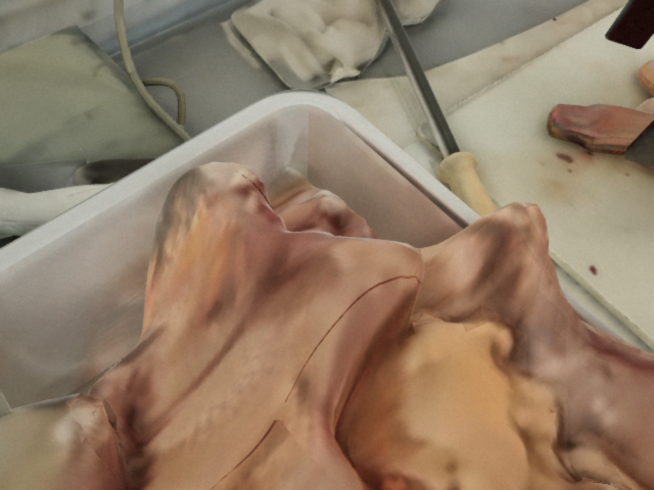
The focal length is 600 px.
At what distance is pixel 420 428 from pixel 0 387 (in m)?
0.20

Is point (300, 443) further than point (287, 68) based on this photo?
No

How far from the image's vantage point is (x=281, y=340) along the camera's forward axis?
17.0cm

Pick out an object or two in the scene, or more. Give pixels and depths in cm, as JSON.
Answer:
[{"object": "power cord", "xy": [157, 110], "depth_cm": 41.0}, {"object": "sharpening steel", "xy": [453, 173], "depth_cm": 42.8}]

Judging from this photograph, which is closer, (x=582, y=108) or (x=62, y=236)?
(x=62, y=236)

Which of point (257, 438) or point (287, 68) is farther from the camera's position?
point (287, 68)

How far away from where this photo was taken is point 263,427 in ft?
0.56

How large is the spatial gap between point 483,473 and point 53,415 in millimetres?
130

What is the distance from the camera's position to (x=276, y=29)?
529 millimetres

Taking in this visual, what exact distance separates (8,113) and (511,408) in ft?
1.27

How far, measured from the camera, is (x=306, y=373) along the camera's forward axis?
0.16 m

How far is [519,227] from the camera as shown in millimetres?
196

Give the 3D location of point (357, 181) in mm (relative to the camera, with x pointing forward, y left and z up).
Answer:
(291, -15, 31)

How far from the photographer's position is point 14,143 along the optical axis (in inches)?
15.78

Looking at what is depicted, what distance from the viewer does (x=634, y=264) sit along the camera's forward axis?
0.41 meters

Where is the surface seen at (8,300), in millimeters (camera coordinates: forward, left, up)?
(245, 130, -23)

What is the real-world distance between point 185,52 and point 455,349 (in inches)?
17.67

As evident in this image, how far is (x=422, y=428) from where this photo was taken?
0.570 feet
